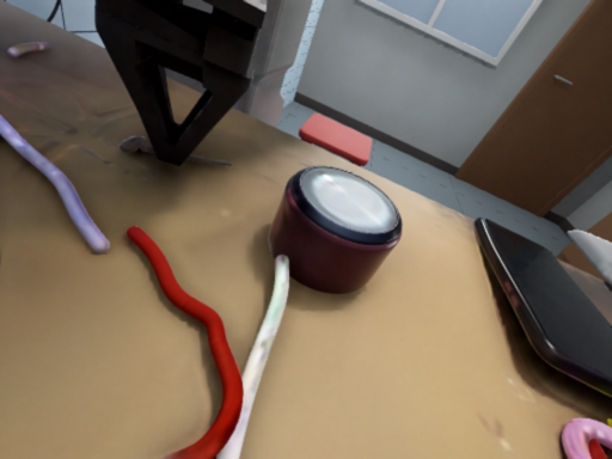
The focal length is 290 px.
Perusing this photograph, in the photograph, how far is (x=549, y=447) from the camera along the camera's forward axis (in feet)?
0.440

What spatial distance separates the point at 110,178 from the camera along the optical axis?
16.2 centimetres

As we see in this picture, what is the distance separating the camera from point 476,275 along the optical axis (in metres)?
0.221

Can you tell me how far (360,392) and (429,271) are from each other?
0.363 feet

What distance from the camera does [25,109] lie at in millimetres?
180

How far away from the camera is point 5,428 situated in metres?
0.079

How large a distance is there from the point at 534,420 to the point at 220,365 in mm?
155

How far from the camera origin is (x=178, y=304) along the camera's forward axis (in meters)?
0.117

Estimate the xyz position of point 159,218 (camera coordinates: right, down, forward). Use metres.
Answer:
(-0.077, -0.006, 0.154)

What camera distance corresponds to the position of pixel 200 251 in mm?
147

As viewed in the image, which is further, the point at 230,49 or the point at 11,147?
the point at 11,147

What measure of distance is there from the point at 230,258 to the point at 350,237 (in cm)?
6.3

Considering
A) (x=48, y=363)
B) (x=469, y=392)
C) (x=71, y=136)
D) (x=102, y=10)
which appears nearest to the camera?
(x=48, y=363)

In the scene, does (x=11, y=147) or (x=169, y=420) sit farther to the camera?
(x=11, y=147)

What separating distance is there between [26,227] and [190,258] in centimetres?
6.7

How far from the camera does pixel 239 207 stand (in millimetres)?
183

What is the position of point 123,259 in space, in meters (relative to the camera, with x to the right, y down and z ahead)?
(-0.081, 0.014, 0.129)
